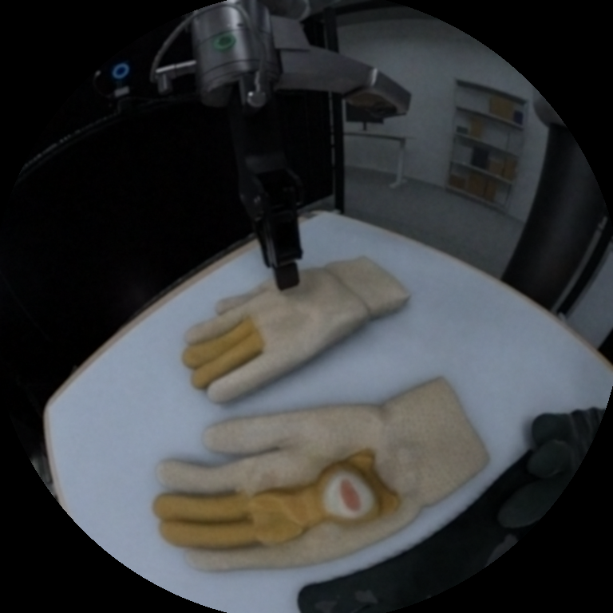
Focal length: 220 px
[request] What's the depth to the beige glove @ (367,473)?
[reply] The beige glove @ (367,473) sits about 8.2 cm away.
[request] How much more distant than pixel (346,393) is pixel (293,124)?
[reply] The gap is 86.1 cm.
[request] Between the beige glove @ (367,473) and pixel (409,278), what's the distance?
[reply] Approximately 18.7 cm.
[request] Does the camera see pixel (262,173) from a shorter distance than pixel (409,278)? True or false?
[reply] True
